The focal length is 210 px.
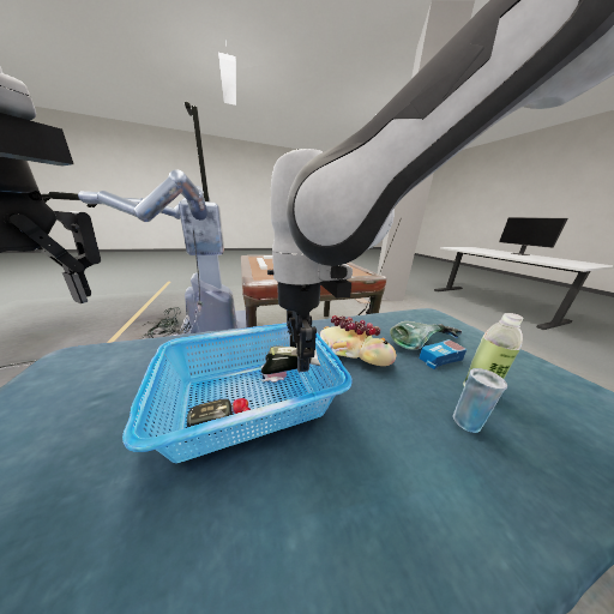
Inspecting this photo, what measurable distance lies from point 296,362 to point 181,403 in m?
0.260

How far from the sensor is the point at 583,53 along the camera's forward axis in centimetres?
13.2

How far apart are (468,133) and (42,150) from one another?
0.326 m

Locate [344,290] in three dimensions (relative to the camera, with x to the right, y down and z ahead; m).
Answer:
(0.062, -0.027, 0.343)

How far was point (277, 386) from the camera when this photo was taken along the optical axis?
0.491m

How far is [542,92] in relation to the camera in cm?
14.8

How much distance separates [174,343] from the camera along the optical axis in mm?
468

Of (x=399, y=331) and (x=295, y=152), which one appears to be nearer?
(x=295, y=152)

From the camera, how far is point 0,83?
14.1 cm

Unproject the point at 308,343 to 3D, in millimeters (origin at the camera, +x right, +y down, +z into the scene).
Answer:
(3, 59, 336)

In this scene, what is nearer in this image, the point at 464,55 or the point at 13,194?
the point at 464,55

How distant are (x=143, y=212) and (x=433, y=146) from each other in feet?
4.260

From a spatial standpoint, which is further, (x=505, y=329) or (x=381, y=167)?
(x=505, y=329)

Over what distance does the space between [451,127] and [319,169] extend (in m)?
0.097

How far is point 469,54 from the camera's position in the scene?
13.5 centimetres

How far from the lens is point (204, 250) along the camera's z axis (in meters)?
1.436

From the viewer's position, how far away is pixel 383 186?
0.551 ft
